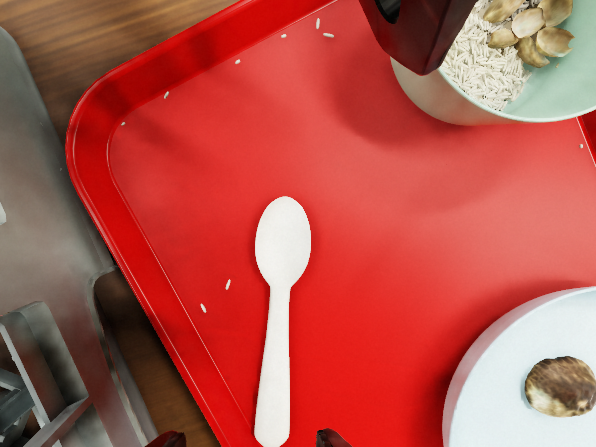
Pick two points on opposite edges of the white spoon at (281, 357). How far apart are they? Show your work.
Physical size ≈ 15.7 cm
Opposite edges: (281, 444), (283, 197)
Apparent size = √((283 - 281)² + (444 - 197)²) = 247 px
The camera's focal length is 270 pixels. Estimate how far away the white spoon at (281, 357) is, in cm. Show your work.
Depth = focal length · physical size / apparent size = 270 · 15.7 / 247 = 17.2 cm
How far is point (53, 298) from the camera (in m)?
0.12
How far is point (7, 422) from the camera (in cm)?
14.2
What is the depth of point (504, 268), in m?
0.17
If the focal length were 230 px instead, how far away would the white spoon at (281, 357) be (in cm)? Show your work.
Depth = focal length · physical size / apparent size = 230 · 15.7 / 247 = 14.6 cm
